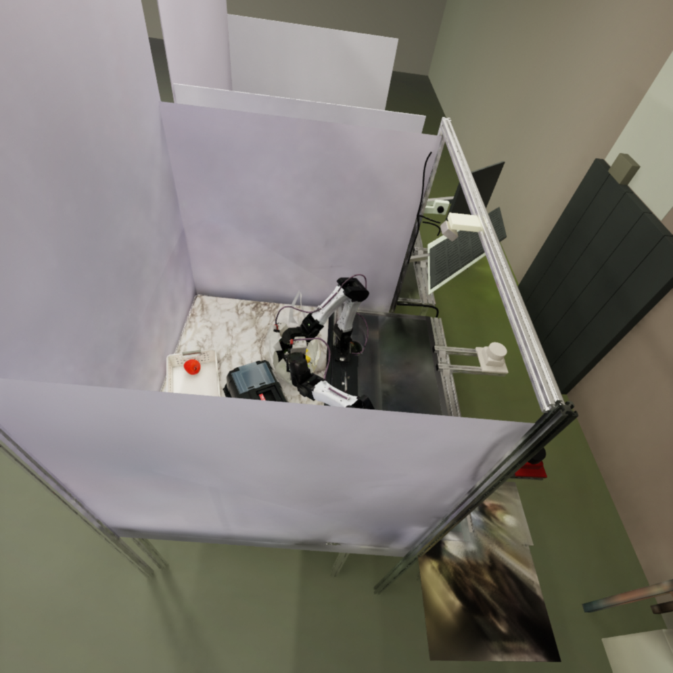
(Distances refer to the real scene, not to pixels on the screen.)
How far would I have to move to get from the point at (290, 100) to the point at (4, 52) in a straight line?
112.3cm
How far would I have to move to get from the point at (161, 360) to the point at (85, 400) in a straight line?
104.2cm
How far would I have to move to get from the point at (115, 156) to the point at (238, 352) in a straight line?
97.8cm
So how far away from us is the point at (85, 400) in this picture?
75.1cm
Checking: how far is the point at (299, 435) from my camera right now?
83.2cm
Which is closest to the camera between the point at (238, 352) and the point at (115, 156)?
the point at (115, 156)
